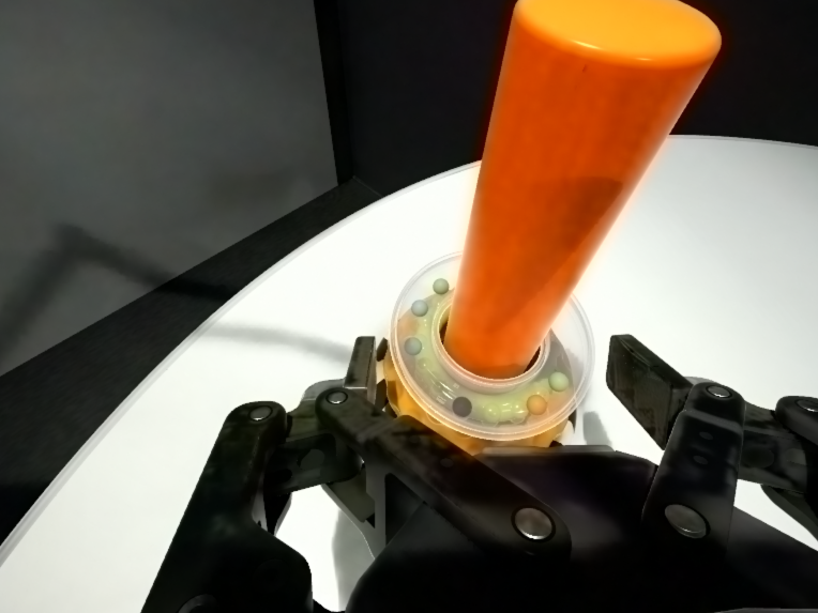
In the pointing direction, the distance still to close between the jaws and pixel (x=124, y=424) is 1.3 inches.
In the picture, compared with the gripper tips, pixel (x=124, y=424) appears lower.
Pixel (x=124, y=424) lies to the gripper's left.
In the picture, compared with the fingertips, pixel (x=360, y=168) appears higher.
